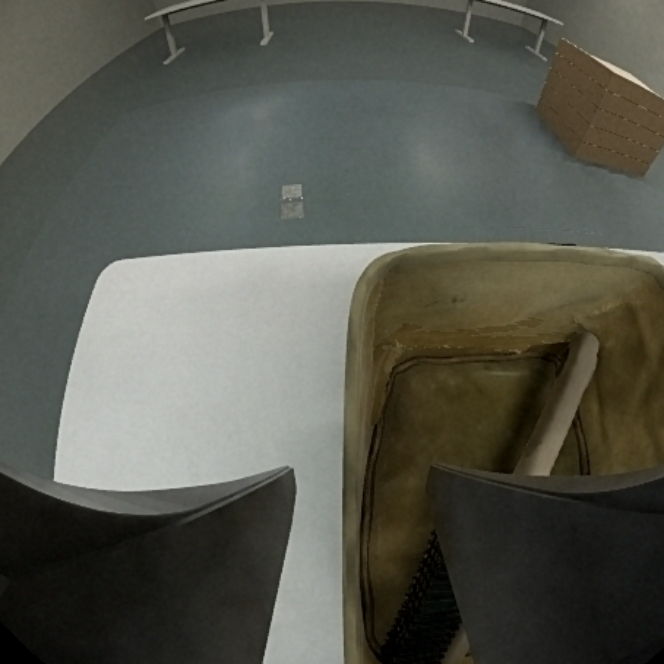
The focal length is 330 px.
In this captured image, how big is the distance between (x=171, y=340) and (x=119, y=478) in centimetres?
16.5

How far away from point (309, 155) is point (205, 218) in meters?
0.658

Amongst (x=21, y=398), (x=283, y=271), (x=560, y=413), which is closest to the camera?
(x=560, y=413)

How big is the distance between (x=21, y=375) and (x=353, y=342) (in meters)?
1.778

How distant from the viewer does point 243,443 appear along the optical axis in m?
0.285

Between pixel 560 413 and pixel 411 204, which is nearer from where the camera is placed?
pixel 560 413

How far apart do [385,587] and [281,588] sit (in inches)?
3.93

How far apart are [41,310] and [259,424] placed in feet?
5.531

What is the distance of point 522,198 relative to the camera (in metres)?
1.416

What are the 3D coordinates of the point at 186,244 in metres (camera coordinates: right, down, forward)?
(-0.655, -0.375, 1.320)

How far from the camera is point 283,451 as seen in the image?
28.2 centimetres

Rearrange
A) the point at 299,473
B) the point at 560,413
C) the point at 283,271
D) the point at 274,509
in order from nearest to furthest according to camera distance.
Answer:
the point at 274,509, the point at 560,413, the point at 299,473, the point at 283,271

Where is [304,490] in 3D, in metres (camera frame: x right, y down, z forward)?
(-0.025, 0.141, 0.267)

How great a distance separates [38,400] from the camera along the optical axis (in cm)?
100.7

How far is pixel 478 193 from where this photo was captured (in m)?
1.423

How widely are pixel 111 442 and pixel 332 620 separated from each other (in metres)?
0.277

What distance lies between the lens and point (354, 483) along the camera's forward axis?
96 millimetres

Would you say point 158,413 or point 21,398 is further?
point 21,398

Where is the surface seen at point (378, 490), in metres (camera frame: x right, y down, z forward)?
(0.033, 0.118, 0.220)

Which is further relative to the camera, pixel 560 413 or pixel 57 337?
pixel 57 337

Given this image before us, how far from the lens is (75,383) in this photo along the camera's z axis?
308 millimetres

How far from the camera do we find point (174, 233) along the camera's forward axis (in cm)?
135.6

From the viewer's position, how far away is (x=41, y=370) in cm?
106.5
